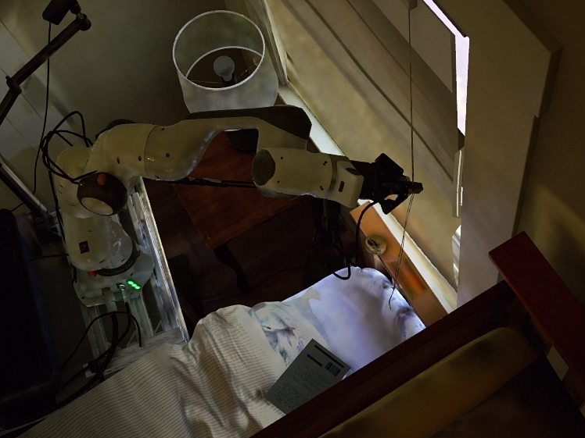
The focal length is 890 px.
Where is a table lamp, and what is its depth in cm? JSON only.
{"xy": [203, 31], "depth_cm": 258.1}
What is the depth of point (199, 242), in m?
3.334
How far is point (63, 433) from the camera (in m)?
2.234
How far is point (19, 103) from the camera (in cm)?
284.5
